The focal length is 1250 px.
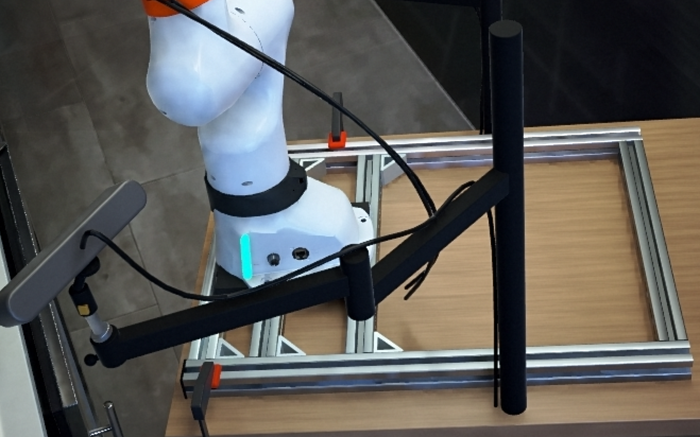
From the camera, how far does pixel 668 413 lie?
1503 mm

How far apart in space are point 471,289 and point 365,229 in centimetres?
16.8

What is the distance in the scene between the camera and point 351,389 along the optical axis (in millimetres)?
1576

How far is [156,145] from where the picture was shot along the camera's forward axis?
10.955 ft

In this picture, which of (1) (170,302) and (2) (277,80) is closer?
(2) (277,80)

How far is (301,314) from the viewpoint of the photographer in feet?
5.577

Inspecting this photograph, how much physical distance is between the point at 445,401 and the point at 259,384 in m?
0.238

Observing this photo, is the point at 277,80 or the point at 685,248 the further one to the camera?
the point at 685,248

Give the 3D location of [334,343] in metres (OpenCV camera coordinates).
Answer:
(-0.021, 0.165, 1.652)

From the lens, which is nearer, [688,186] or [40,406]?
[40,406]

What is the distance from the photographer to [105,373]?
2712mm

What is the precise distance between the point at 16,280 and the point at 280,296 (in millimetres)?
243

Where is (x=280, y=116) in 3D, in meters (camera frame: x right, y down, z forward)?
(-0.088, -0.131, 1.594)

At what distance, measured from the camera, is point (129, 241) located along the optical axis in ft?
9.995

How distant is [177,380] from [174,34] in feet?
1.530

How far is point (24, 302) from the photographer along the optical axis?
1000 mm

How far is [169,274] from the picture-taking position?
2940mm

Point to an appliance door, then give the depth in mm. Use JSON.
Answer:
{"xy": [58, 369], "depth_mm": 1604}
